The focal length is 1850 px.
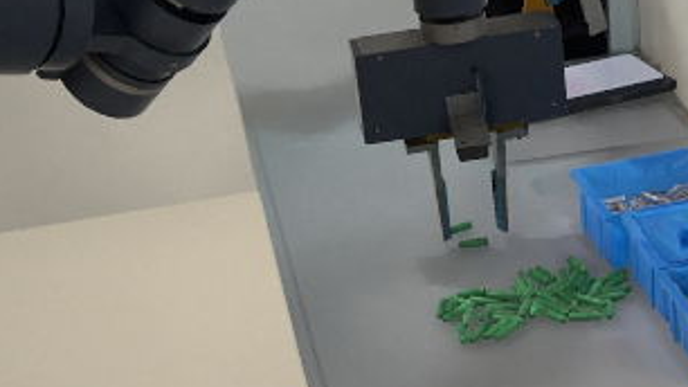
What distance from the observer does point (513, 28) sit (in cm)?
141.5

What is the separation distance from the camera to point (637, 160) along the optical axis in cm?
149.6

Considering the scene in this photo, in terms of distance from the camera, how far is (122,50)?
3.859ft

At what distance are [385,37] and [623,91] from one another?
0.38 meters

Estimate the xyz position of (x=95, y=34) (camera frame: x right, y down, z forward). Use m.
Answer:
(-0.154, -0.098, 1.150)

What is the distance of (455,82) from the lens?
1416mm

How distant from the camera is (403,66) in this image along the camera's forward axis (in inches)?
55.40

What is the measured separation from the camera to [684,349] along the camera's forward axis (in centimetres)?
129.7

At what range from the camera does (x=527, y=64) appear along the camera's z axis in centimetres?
141.7

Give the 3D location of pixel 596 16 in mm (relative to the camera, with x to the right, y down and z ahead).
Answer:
(231, -161, 1685)

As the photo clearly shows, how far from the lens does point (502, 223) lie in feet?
4.87
